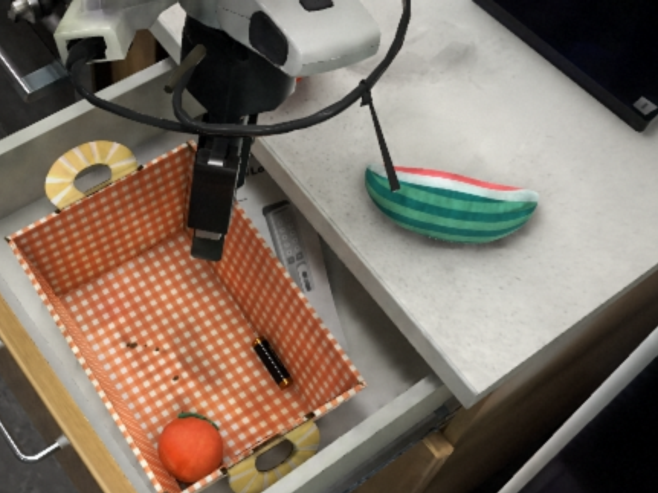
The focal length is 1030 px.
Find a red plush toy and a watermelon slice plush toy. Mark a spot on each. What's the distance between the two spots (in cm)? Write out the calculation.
Red plush toy: pixel (190, 438), depth: about 81.1 cm
Watermelon slice plush toy: pixel (451, 214), depth: about 77.1 cm
Difference in the image plane: about 26.4 cm
Depth difference = 81.1 - 77.1 = 4.0 cm
Total distance = sqrt(difference in the image plane^2 + depth difference^2) = sqrt(26.4^2 + 4.0^2) = 26.7 cm
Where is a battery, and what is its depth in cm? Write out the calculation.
Pixel: (260, 350)
Edges: (256, 339), (288, 387)
Size in pixels = sqrt((288 - 256)^2 + (387 - 339)^2) = 58 px
Real size: about 5.1 cm
Distance from the camera = focal length * real size / size in pixels = 1030 * 5.1 / 58 = 90.6 cm
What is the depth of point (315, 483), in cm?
79.9
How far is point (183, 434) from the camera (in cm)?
81.3
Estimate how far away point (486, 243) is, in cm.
81.0
